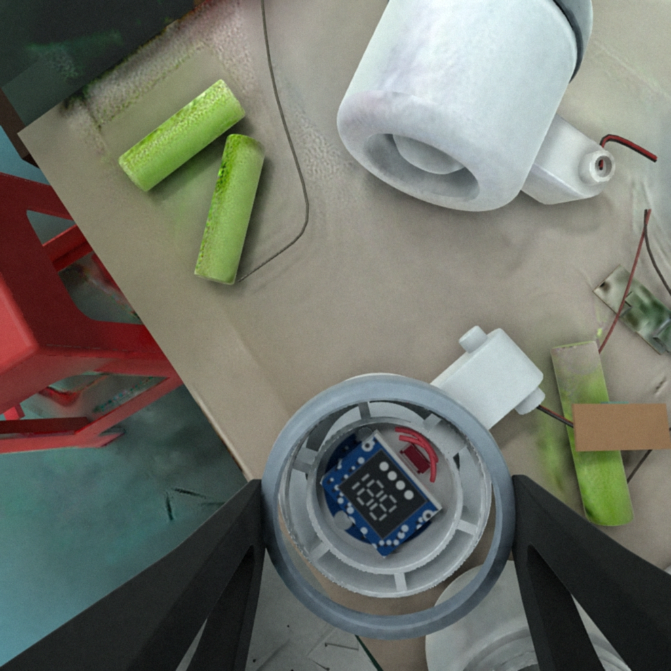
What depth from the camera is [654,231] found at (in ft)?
0.541

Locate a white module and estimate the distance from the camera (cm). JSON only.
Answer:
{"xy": [436, 97], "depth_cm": 11.3}

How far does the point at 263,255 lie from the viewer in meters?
0.175

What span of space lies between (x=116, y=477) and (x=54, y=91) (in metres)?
0.875

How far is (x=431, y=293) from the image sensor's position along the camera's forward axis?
0.558ft

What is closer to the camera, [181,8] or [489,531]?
[489,531]

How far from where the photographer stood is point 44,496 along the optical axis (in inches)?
36.60

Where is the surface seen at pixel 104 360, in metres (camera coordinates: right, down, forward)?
(-0.270, 0.029, 0.554)

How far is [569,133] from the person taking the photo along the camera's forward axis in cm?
14.4

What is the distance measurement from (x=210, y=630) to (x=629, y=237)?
0.173 meters

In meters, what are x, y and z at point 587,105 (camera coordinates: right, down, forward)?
(0.089, -0.082, 0.168)

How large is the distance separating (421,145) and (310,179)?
0.172 feet

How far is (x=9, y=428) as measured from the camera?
2.302 feet

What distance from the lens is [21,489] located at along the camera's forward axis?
3.062 ft

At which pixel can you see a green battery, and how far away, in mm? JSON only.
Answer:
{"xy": [151, 168], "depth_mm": 167}

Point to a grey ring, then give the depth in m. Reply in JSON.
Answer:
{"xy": [432, 622], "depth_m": 0.103}

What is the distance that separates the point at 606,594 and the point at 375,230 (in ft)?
0.431

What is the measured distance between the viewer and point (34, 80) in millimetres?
194

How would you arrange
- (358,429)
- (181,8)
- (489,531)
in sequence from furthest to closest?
(181,8) → (489,531) → (358,429)

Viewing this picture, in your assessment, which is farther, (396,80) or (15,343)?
(15,343)

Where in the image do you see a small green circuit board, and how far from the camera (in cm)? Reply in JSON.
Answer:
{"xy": [647, 324], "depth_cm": 16.2}
